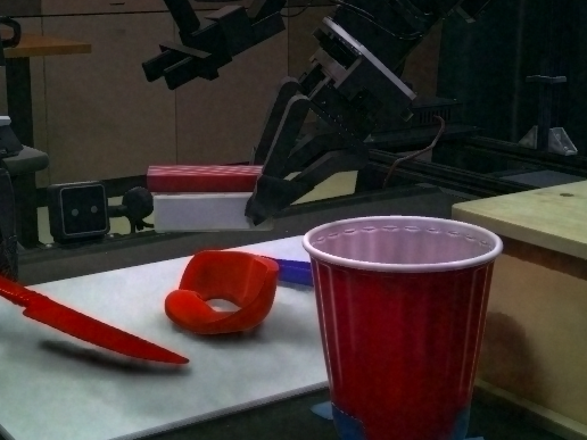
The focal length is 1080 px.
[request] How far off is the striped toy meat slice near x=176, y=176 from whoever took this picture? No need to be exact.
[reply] 63 cm
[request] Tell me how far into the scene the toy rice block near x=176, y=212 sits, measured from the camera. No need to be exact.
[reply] 63 cm
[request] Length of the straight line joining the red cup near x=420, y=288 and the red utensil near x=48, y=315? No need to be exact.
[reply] 27 cm
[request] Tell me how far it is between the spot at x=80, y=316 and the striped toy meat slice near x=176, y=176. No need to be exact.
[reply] 12 cm
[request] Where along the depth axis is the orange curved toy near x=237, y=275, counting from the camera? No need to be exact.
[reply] 77 cm
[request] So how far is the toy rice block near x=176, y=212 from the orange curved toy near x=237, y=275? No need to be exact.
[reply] 14 cm
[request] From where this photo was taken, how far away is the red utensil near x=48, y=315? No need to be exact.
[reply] 68 cm
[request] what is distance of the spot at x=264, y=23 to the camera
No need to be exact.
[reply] 122 cm
